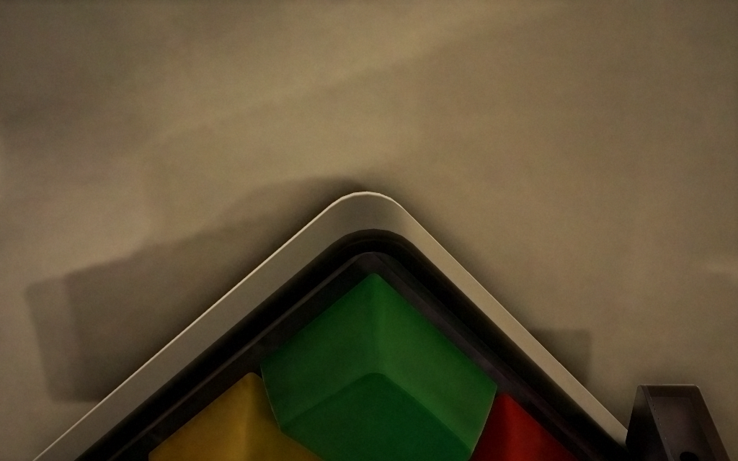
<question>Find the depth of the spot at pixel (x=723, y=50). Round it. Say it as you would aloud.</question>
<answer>Ten centimetres</answer>
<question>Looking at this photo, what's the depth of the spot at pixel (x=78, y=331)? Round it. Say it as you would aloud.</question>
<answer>Twelve centimetres</answer>
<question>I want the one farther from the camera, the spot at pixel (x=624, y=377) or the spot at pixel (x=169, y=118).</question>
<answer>The spot at pixel (x=624, y=377)</answer>
